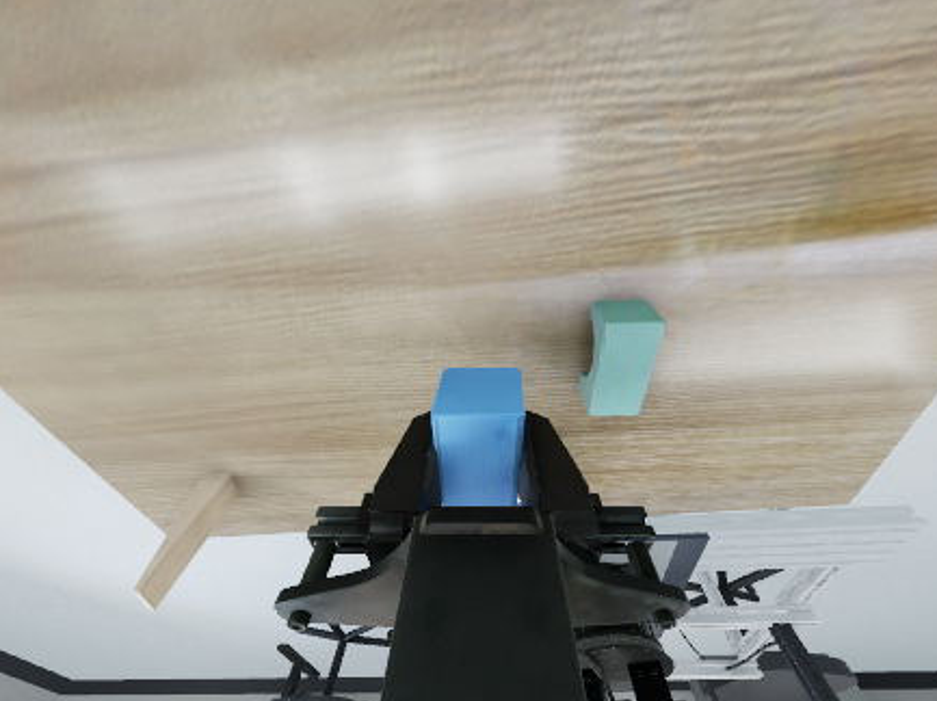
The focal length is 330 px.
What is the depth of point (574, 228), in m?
0.17
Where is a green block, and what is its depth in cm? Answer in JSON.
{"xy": [622, 340], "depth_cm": 17.1}
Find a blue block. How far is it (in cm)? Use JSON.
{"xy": [464, 440], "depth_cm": 10.9}
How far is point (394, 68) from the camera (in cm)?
13.7
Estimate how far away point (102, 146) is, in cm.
15.4
